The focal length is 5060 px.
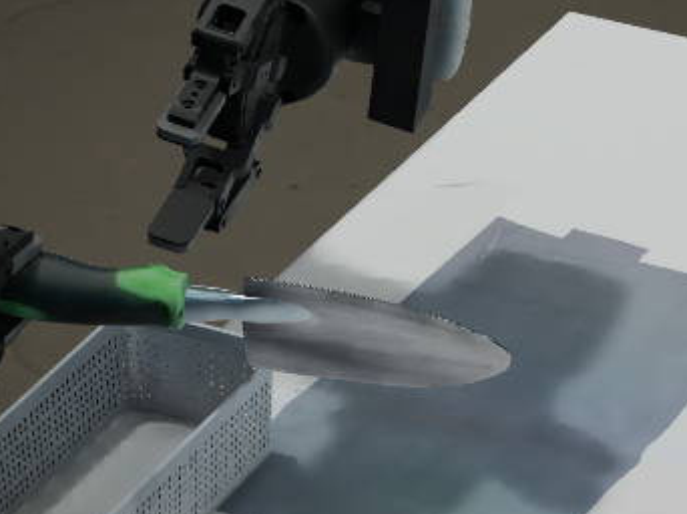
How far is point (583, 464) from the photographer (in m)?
2.610

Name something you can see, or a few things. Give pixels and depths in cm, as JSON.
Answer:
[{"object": "garden trowel", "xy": [358, 344], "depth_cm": 243.1}]

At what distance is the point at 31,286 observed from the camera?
2.418m

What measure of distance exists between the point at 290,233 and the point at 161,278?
6.327 feet

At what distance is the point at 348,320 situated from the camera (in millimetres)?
2420

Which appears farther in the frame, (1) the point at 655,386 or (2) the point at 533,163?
(2) the point at 533,163

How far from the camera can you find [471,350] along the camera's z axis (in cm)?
241.2

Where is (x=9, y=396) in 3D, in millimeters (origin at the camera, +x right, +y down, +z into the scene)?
(-273, 114, 4137)

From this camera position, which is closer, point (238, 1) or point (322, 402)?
point (238, 1)

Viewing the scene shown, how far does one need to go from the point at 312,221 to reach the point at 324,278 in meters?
1.581

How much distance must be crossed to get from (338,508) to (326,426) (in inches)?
3.13

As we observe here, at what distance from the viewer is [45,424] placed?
8.518 ft

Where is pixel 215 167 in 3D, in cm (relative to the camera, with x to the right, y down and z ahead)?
(-6.4, -4.5, 252.6)

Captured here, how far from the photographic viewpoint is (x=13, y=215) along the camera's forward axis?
4395 millimetres

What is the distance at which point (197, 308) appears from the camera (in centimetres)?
241.8

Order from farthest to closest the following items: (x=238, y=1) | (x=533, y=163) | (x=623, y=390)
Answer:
(x=533, y=163) → (x=623, y=390) → (x=238, y=1)

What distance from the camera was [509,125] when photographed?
9.604ft

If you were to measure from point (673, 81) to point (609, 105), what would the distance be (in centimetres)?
4.7
